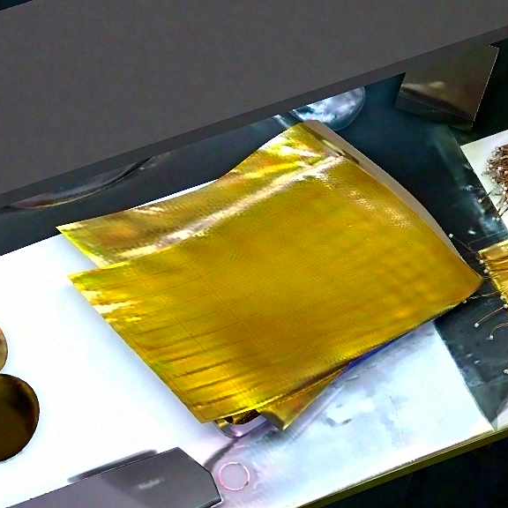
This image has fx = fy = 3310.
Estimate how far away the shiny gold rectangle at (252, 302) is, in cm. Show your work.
Real span ≈ 44.2 cm
Edges: (136, 353), (429, 226)
Apparent span = √((429 − 136)² + (353 − 226)²) = 319 px
Depth = focal length × real span / apparent span = 3310 × 44.2 / 319 = 458.6 cm
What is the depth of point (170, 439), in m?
4.267
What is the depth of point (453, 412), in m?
4.328
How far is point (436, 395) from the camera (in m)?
4.338
